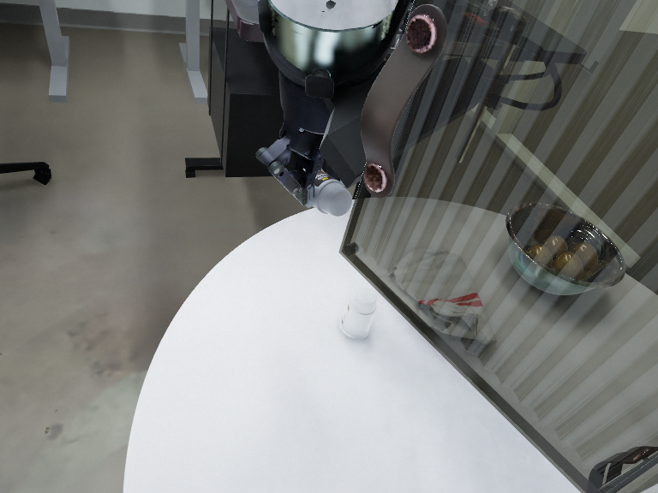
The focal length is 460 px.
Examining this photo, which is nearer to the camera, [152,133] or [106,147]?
[106,147]

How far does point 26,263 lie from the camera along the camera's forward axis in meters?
1.490

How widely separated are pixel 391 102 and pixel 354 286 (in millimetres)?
515

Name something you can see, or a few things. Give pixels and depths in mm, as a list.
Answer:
- white shaker [356, 318]: 606 mm
- pepper shaker [328, 194]: 465 mm

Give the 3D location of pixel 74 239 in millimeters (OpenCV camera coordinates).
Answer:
(-879, -25, 1598)

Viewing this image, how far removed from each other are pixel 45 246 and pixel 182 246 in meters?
0.440

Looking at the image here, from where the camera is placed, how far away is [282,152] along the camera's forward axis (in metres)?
0.396

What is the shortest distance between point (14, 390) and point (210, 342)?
95.0 centimetres

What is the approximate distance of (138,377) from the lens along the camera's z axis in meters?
1.297

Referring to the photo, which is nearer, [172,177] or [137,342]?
[137,342]

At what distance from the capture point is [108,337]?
4.473 ft

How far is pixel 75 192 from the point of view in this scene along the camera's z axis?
5.771 ft

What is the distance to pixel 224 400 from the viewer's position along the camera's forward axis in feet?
1.750

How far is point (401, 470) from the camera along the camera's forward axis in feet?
1.695

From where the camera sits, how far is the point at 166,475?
0.466m

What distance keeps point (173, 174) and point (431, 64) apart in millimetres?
1902

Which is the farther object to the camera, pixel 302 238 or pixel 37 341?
pixel 37 341

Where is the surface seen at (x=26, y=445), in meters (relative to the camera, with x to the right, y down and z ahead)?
(-0.735, 0.484, 1.121)
